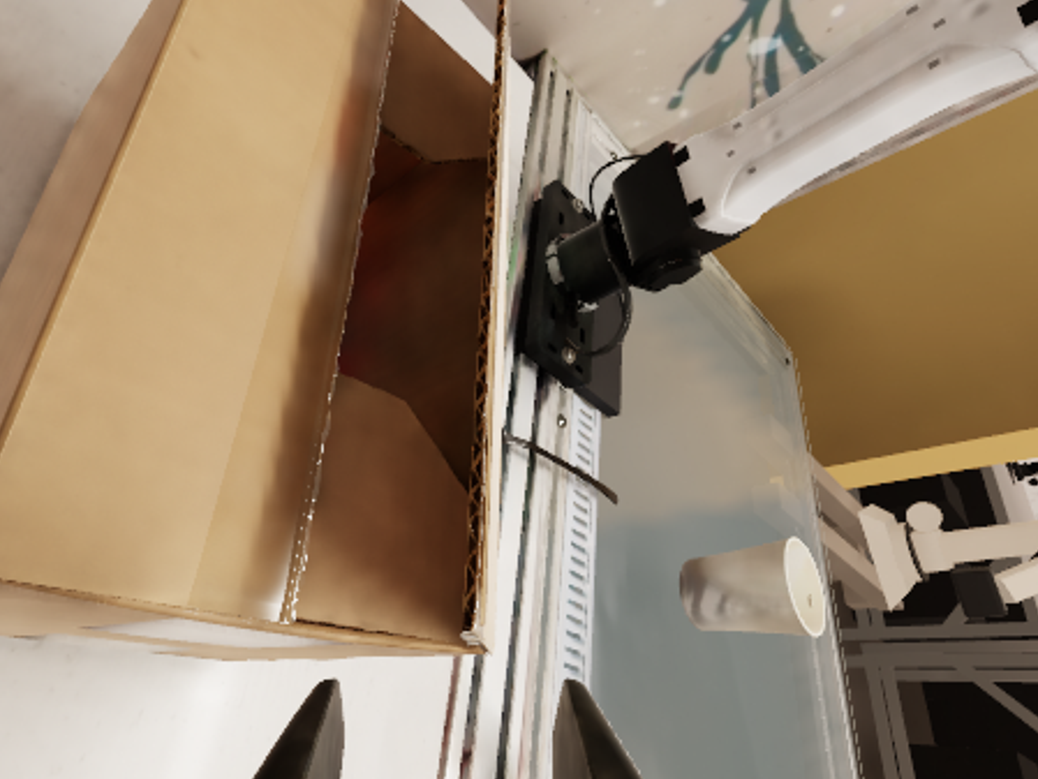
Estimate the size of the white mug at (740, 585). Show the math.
Physical size ≈ 12.2 cm
Edges: (679, 585), (820, 585)
Apparent size = 820 - 679 = 141 px
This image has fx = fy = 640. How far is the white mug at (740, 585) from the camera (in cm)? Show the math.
Distance = focal length · physical size / apparent size = 640 · 12.2 / 141 = 55.4 cm
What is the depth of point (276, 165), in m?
0.178
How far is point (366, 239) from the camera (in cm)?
33.7
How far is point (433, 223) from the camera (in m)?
0.292
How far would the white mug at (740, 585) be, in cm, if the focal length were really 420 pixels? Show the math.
Distance = focal length · physical size / apparent size = 420 · 12.2 / 141 = 36.3 cm
